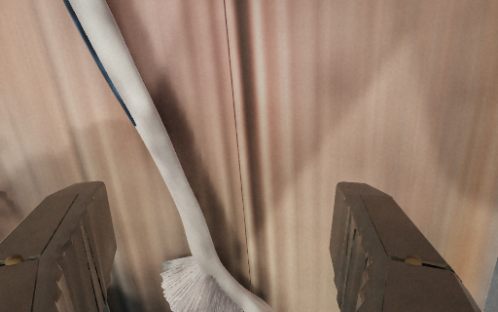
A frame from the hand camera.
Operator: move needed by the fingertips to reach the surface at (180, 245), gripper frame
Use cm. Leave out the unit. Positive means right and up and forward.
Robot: -3.5, -9.7, +9.9
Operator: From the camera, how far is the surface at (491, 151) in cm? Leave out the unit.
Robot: 23.3
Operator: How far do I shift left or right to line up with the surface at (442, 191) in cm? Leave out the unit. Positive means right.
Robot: +11.6
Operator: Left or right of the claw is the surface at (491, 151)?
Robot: right
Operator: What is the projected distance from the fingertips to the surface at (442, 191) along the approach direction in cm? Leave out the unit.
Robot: 10.0
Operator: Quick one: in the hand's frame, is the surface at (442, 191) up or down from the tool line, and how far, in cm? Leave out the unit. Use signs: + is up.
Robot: -5.8
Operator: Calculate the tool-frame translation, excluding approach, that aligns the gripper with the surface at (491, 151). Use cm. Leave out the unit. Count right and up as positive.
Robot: +13.7, -3.3
